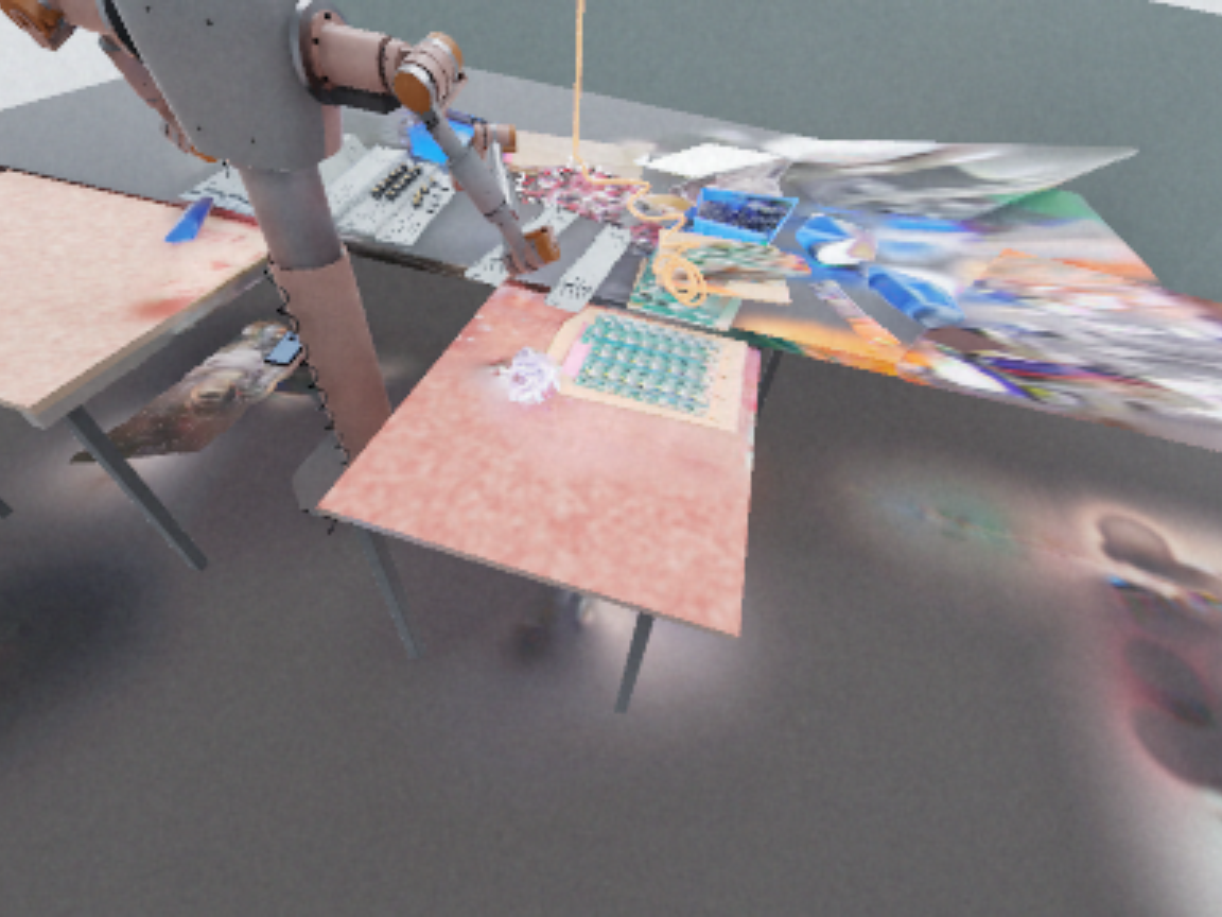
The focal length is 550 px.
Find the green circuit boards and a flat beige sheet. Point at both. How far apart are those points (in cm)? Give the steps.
Green circuit boards: at (618, 370), depth ≈ 135.8 cm
Flat beige sheet: at (720, 402), depth ≈ 134.1 cm
Gap across the image ≈ 26.0 cm
Depth gap = 135.8 - 134.1 = 1.7 cm
Total distance = sqrt(gap across the image^2 + depth gap^2) = sqrt(26.0^2 + 1.7^2) = 26.1 cm
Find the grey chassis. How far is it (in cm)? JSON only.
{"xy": [593, 265], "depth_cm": 164.6}
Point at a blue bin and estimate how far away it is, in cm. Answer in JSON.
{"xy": [765, 224], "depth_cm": 182.2}
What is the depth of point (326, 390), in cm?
157.7
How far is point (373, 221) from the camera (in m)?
1.659
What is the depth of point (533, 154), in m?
2.037
